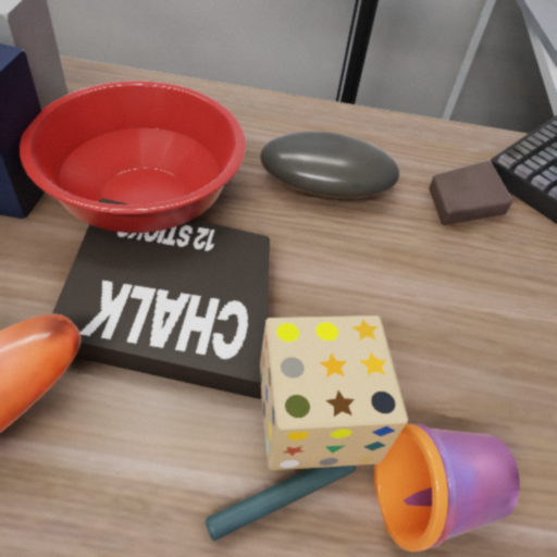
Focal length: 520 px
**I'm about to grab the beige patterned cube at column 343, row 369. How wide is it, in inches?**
Approximately 2.8in.

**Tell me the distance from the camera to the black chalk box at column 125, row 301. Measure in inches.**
It's 13.0in away.

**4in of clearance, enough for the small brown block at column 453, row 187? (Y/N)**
Y

